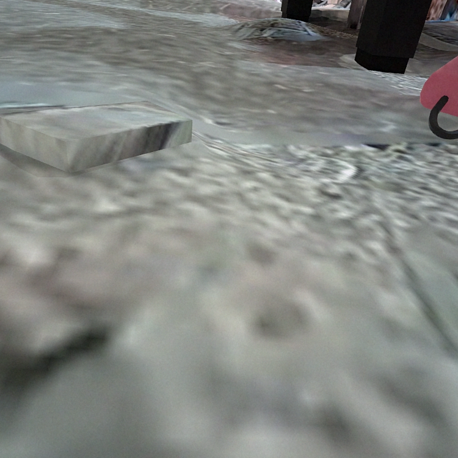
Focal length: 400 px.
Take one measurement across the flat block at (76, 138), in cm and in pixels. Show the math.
Actual size ≈ 7.9 cm
Endpoints: (4, 145), (192, 129)
Size in pixels = √((192 - 4)² + (145 - 129)²) = 189 px
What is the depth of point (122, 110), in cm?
17.9
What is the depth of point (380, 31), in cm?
48.6
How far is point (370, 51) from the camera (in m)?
0.50
